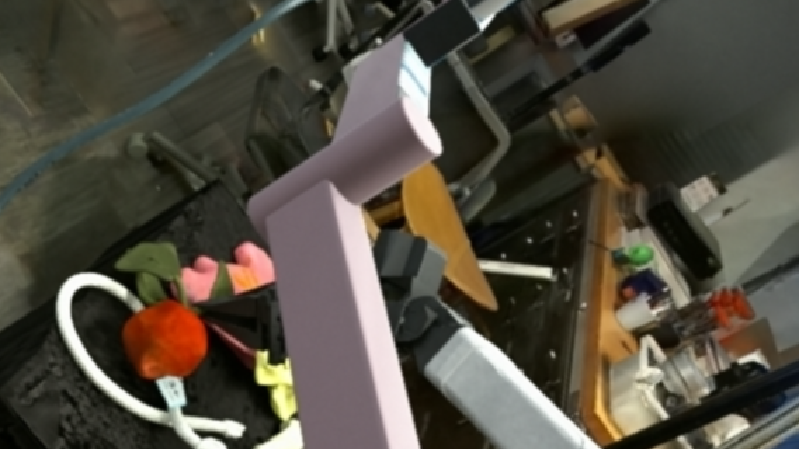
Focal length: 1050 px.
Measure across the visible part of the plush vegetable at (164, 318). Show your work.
Actual size ≈ 17.7 cm
Opposite edges: (156, 244), (174, 406)
Size in the image = sqrt((174 - 156)^2 + (406 - 244)^2) = 163 px
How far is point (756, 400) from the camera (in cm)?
128.7
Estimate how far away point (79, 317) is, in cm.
103.5
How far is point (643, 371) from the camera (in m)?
2.028
